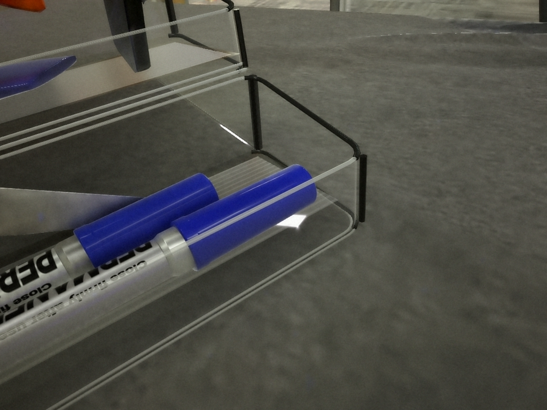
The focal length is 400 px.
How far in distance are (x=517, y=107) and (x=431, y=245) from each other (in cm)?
13.0

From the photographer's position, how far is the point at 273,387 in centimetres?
11.1

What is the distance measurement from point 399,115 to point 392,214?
86 millimetres

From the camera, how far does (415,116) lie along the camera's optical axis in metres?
0.22

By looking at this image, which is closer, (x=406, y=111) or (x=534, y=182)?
(x=534, y=182)

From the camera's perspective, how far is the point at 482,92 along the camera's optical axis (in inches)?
9.43

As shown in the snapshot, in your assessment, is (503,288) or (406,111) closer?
(503,288)

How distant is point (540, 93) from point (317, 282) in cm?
19.3

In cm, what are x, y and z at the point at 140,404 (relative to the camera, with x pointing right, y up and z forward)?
(-3.6, -5.5, 11.0)

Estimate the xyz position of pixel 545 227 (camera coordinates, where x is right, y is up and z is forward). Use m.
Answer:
(0.101, -0.008, 0.149)

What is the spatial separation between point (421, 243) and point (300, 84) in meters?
0.15

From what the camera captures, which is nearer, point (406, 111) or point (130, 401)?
point (130, 401)

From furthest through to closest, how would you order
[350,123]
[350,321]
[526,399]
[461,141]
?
[350,123] → [461,141] → [350,321] → [526,399]

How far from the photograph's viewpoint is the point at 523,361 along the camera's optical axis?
4.30 inches

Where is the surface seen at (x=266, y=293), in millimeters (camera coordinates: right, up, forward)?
(-2, -30, 133)

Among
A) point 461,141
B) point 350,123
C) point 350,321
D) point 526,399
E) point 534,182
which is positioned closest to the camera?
point 526,399

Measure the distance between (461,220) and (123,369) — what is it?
0.424 feet

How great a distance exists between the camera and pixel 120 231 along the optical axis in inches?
4.94

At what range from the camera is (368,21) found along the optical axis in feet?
1.20

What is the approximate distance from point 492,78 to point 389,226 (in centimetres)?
15.8

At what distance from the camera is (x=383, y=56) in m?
0.29

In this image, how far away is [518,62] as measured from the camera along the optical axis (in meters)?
0.27

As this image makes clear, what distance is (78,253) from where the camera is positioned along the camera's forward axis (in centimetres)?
12.1
